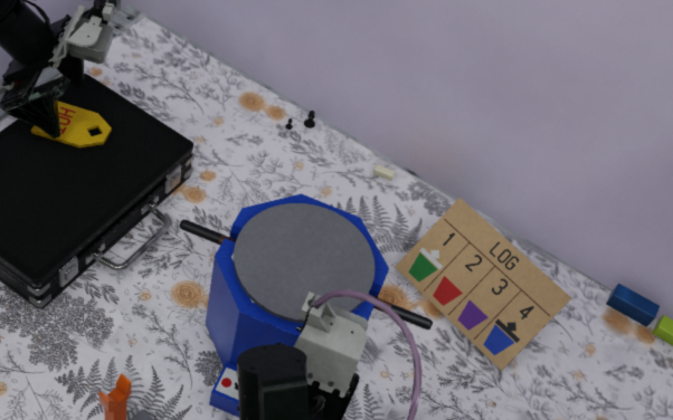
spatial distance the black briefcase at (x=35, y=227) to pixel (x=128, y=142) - 17.8 cm
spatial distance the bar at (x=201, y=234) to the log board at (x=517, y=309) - 41.7 cm
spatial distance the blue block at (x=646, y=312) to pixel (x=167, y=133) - 69.3 cm
